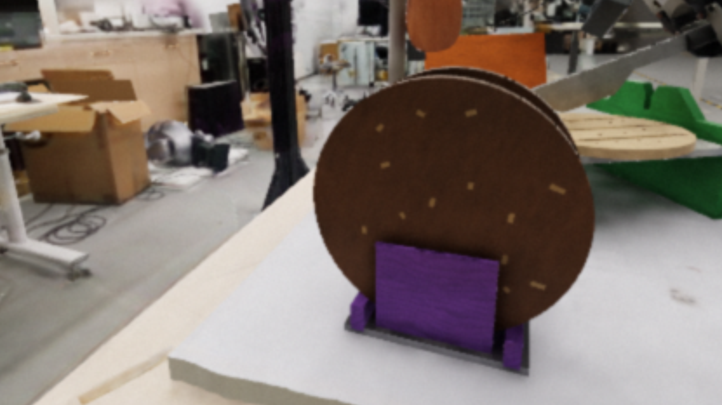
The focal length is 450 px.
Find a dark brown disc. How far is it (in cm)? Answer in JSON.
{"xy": [435, 172], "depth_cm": 27.5}
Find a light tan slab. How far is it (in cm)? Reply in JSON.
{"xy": [594, 127], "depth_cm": 50.0}
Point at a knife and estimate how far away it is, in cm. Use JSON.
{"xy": [604, 77], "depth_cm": 52.6}
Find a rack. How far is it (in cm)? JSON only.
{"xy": [449, 317], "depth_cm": 29.0}
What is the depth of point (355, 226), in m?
0.307
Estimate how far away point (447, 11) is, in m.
0.471
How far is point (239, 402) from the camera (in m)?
0.289
